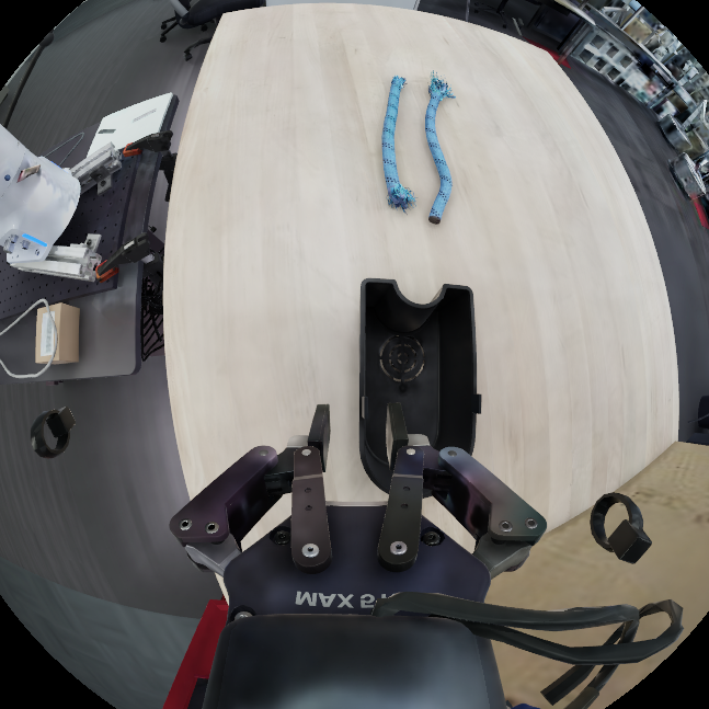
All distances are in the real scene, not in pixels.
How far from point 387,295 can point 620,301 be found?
1.290 feet

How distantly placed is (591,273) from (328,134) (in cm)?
39.9

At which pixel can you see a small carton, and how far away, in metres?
(69,317), 0.337 metres

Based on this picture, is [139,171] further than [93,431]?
No

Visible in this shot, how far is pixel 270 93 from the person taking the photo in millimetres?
289

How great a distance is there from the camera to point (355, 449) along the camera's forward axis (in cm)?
27.5

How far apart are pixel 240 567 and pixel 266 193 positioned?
31.9 cm

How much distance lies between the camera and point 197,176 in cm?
27.2

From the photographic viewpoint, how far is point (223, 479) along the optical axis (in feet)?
0.355

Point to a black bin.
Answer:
(430, 404)

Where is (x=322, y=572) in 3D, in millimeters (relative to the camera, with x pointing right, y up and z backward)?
(-10, -66, -75)

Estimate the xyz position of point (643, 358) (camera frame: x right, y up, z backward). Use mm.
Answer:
(473, -13, -335)

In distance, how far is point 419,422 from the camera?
0.280 m

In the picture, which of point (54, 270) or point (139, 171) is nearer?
point (54, 270)

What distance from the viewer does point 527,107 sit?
0.343 m

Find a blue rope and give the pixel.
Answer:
(388, 125)

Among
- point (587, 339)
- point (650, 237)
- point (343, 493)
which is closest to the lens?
point (343, 493)

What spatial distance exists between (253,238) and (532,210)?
1.134 feet

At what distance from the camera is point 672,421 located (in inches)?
13.53

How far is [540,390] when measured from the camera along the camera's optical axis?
0.303m
